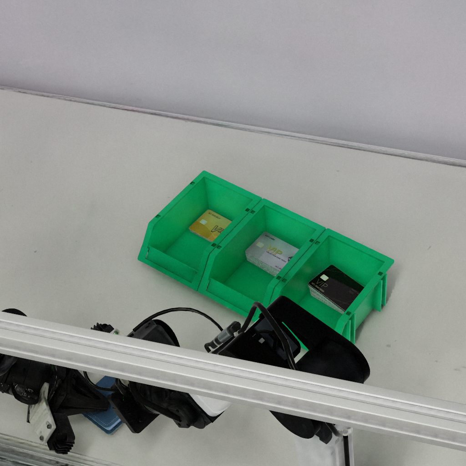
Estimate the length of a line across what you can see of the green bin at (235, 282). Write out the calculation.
True size ≈ 18.7 cm
Edge pixels: (220, 304), (290, 211)
Size in the image = sqrt((290 - 220)^2 + (304 - 211)^2) = 116 px
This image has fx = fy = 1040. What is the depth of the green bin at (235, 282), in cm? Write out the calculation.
Distance from the camera = focal length * true size / size in the image = 1040 * 18.7 / 116 = 167.7 cm
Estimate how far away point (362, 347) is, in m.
1.554
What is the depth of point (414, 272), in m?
1.644
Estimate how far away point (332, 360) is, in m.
1.033
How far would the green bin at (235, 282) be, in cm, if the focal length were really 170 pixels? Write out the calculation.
Distance from the camera = focal length * true size / size in the image = 170 * 18.7 / 116 = 27.4 cm
